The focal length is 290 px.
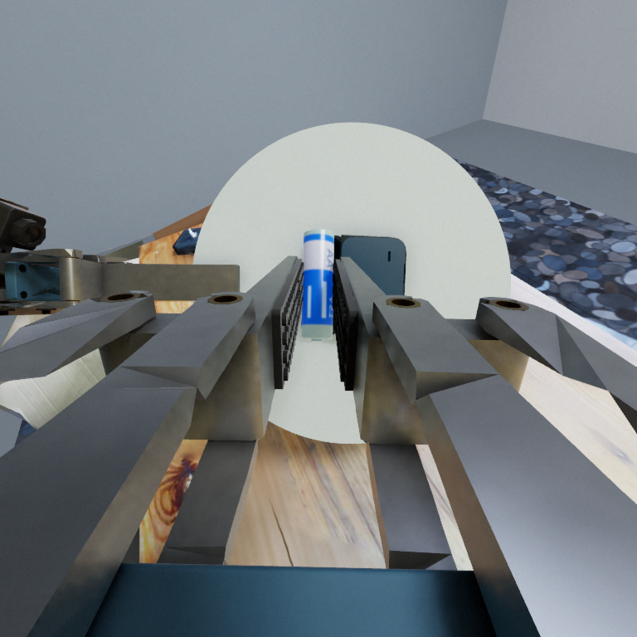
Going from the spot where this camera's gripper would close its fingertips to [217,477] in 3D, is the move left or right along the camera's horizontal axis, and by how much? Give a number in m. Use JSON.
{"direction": "left", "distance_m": 0.017}

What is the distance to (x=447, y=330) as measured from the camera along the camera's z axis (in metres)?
0.040

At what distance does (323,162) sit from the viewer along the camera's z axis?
0.185 meters

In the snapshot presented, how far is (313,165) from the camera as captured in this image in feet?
0.606

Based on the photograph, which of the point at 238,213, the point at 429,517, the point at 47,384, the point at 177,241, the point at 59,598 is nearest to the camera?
the point at 59,598

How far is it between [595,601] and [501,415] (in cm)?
1.2

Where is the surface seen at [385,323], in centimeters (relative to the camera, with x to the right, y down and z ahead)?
(1.0, 0.1, 4.3)

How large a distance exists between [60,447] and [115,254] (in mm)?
1035

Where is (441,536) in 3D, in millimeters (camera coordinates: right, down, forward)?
(17, 30, 41)

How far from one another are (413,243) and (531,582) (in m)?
0.192

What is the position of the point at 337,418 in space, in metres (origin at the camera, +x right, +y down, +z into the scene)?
(0.012, 0.065, 0.191)

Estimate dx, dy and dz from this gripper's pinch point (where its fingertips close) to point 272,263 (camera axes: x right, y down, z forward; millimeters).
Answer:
(-29, -19, 54)

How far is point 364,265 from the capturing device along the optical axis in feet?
0.578

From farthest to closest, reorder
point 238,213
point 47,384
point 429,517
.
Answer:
point 47,384
point 238,213
point 429,517

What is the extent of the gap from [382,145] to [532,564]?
0.212m

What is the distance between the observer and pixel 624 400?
2.8cm

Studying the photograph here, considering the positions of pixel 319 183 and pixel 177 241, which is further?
pixel 177 241

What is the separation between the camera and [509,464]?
1.9 centimetres

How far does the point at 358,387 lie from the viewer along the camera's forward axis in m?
0.061

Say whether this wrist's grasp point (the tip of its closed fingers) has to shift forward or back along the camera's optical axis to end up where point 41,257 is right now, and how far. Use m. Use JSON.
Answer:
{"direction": "forward", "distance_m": 0.038}

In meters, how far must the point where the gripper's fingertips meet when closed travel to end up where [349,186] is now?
0.088

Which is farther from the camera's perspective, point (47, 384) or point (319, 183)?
point (47, 384)

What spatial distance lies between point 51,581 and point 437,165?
0.730 ft

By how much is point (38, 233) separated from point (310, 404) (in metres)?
0.209

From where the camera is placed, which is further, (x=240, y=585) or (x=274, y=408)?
(x=274, y=408)

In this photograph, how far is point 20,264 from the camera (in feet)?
0.552

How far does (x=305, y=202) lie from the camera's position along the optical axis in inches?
7.30
